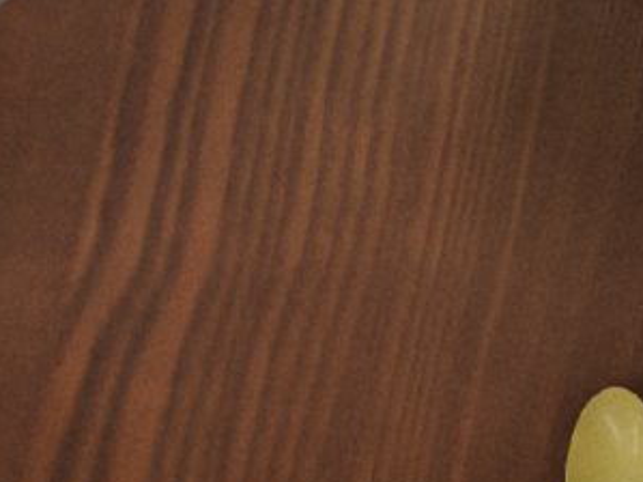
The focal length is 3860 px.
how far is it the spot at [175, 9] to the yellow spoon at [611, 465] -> 0.23 meters
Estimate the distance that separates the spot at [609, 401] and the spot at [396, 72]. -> 0.15 meters
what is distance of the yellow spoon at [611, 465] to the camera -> 1.33 meters
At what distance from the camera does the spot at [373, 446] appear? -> 1.34 meters
